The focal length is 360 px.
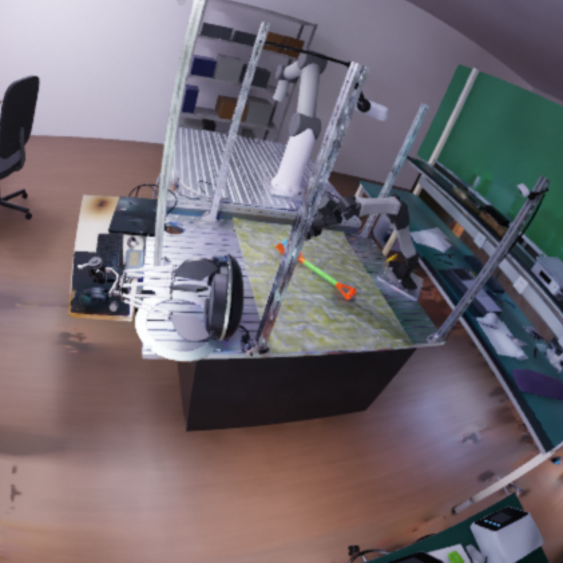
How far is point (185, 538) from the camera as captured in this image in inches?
45.65

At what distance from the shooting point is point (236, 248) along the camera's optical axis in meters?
1.497

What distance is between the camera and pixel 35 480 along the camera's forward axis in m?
1.104

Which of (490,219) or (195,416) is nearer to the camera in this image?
(195,416)

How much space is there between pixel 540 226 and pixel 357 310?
1.446m

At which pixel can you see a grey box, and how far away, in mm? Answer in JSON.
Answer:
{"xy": [551, 284], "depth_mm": 1462}

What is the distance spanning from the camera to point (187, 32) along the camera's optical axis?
748mm

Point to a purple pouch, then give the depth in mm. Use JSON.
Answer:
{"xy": [555, 391], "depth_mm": 1323}

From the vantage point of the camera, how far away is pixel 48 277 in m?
1.982

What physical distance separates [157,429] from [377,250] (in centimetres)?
144.9

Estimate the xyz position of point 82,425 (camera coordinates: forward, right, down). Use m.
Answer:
(1.389, -0.937, 0.668)

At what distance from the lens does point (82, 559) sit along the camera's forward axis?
3.077 feet

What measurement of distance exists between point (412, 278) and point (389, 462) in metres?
1.002

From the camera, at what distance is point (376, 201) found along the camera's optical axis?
1.328 m

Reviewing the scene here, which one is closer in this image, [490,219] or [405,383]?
[490,219]

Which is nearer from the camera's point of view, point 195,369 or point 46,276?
point 195,369

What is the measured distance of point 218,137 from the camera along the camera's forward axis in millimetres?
2413

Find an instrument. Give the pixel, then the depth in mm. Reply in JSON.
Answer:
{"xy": [508, 543], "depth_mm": 648}

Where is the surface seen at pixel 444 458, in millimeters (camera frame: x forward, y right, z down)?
(1783, 958, 1060)

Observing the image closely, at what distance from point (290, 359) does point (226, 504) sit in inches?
29.52
